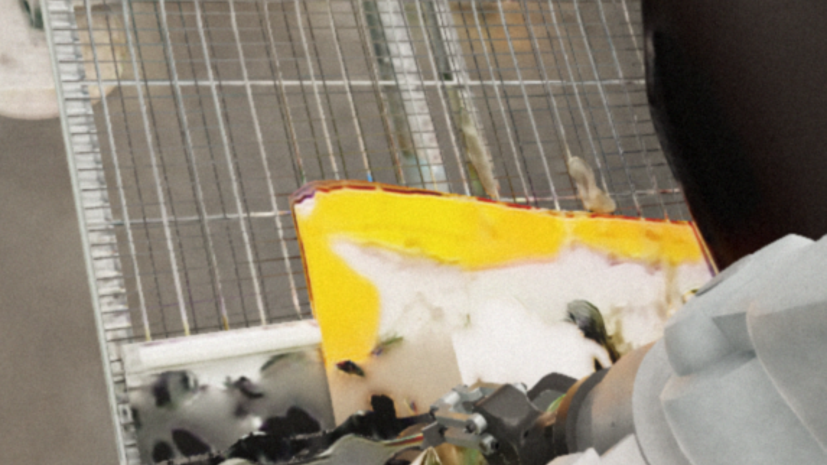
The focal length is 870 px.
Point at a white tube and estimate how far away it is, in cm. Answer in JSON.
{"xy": [136, 363], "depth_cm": 67.8}
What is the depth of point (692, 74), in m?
0.904
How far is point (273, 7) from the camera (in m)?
1.520
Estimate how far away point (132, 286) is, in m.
1.308
